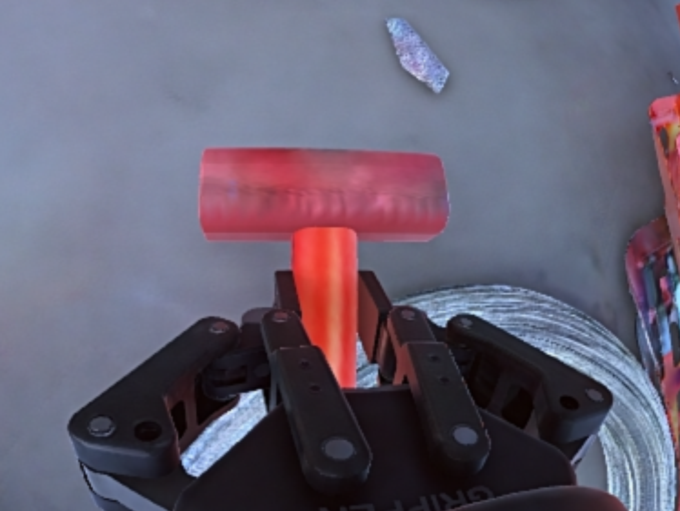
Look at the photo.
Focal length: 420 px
Out of the spot at (353, 326) and the speckled lavender shard located at (413, 57), closest to the camera is the spot at (353, 326).
Out of the spot at (315, 371) and the spot at (648, 279), closest to the camera is the spot at (315, 371).
Out of the spot at (359, 304) and the spot at (473, 373), closest to the camera is the spot at (473, 373).
Out of the spot at (291, 340) and the spot at (470, 288), closest to the camera is the spot at (291, 340).
